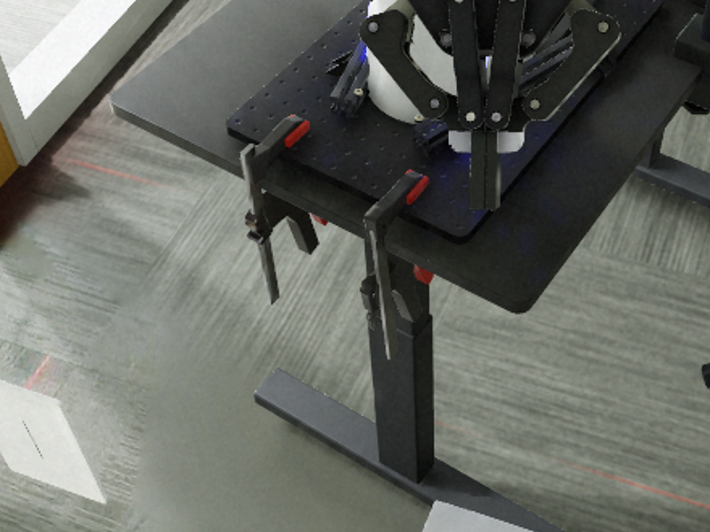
Question: Need the farther of the white wall switch located at <21, 436> and the spot at <262, 466> from the camera.
Answer: Looks like the spot at <262, 466>.

Question: Judging from the image, how far is the white wall switch located at <21, 436> from the spot at <694, 139>?
Answer: Roughly 1.97 m.

Question: Compute the norm of the vector from the spot at <68, 469> to the spot at <262, 466>.
Answer: Roughly 1.21 m.

Question: Give the depth of the spot at <0, 511> relative to the camera.
Answer: Close to 1.90 m.

Question: Which is further into the scene, the spot at <694, 139> or the spot at <68, 469>?
Answer: The spot at <694, 139>.

Question: Find the real distance, not the image one, between the spot at <688, 321> and the spot at <157, 299>.
Answer: Looks like 1.04 m.

